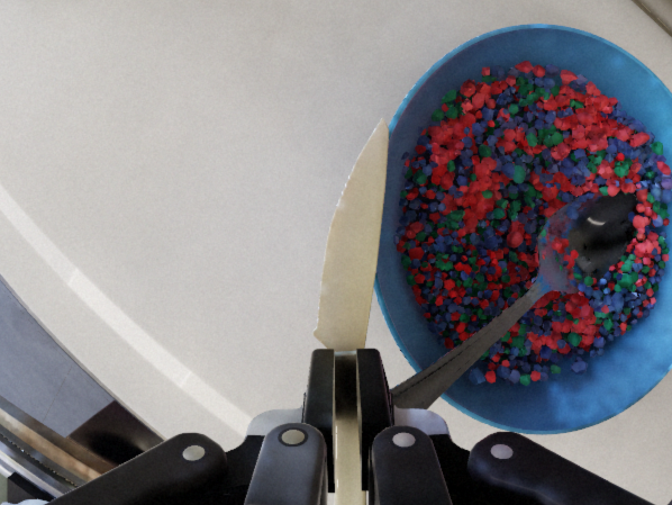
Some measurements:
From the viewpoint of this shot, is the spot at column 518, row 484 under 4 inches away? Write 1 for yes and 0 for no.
1
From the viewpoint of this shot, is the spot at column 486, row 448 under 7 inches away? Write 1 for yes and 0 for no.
1
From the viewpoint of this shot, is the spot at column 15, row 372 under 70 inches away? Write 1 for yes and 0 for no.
1
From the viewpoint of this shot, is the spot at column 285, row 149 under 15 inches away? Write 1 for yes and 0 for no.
1
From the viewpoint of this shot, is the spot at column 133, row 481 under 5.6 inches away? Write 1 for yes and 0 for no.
1
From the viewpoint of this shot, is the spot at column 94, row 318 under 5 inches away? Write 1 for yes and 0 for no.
0
